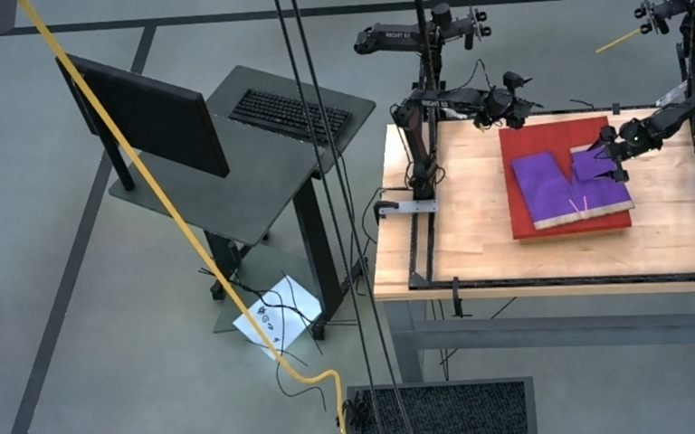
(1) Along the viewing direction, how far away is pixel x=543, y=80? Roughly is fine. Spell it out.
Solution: five hundred six centimetres
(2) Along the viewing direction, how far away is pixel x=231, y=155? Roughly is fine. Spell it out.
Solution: three hundred sixty-eight centimetres
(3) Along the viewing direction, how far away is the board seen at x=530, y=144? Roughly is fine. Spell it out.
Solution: three hundred fifty-six centimetres
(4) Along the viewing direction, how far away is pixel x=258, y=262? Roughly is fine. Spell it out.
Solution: four hundred forty-nine centimetres
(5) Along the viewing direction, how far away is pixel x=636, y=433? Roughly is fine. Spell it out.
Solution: three hundred eighty-one centimetres
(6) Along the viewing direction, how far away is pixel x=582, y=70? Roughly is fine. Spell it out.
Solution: five hundred six centimetres
